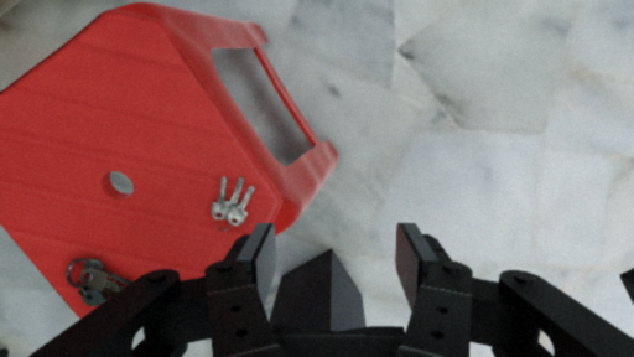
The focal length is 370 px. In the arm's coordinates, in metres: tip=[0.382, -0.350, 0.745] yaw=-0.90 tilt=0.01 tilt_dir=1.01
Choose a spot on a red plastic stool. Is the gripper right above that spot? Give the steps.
Red plastic stool: pixel (162, 76)
Where the gripper would land: (334, 120)
Gap right in the image ≈ -0.163 m
Gap up in the image ≈ 0.079 m
Image right, in the arm's axes = (cos(yaw), sin(yaw)) = (cos(-0.90), sin(-0.90)) = (0.622, -0.783)
Image up, in the arm's axes = (-sin(yaw), cos(yaw)) = (0.783, 0.622)
Move = gap right × image right + gap up × image up = -0.163 × (0.622, -0.783) + 0.079 × (0.783, 0.622) = (-0.040, 0.177) m
Target = tip + move = (0.382, -0.350) + (-0.040, 0.177) = (0.342, -0.173) m
Length of the move = √((-0.040)² + 0.177²) = 0.181 m
Lined up (within 0.02 m)? 0.181 ≥ 0.02, so no
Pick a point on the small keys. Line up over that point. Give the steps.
Small keys: pixel (222, 207)
Where the gripper would land: (334, 120)
Gap right in the image ≈ -0.114 m
Gap up in the image ≈ -0.051 m
Image right, in the arm's axes = (cos(yaw), sin(yaw)) = (cos(-0.90), sin(-0.90)) = (0.622, -0.783)
Image up, in the arm's axes = (-sin(yaw), cos(yaw)) = (0.783, 0.622)
Move = gap right × image right + gap up × image up = -0.114 × (0.622, -0.783) + (-0.051) × (0.783, 0.622) = (-0.111, 0.058) m
Target = tip + move = (0.382, -0.350) + (-0.111, 0.058) = (0.271, -0.292) m
Length of the move = √((-0.111)² + 0.058²) = 0.125 m
Lined up before moving (within 0.02 m)? 0.125 ≥ 0.02, so no
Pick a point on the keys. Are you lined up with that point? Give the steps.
Keys: pixel (92, 293)
Where the gripper would land: (334, 120)
Gap right in the image ≈ -0.259 m
Gap up in the image ≈ -0.142 m
Image right, in the arm's axes = (cos(yaw), sin(yaw)) = (cos(-0.90), sin(-0.90)) = (0.622, -0.783)
Image up, in the arm's axes = (-sin(yaw), cos(yaw)) = (0.783, 0.622)
Move = gap right × image right + gap up × image up = -0.259 × (0.622, -0.783) + (-0.142) × (0.783, 0.622) = (-0.272, 0.114) m
Target = tip + move = (0.382, -0.350) + (-0.272, 0.114) = (0.110, -0.236) m
Length of the move = √((-0.272)² + 0.114²) = 0.295 m
Lined up (within 0.02 m)? 0.295 ≥ 0.02, so no
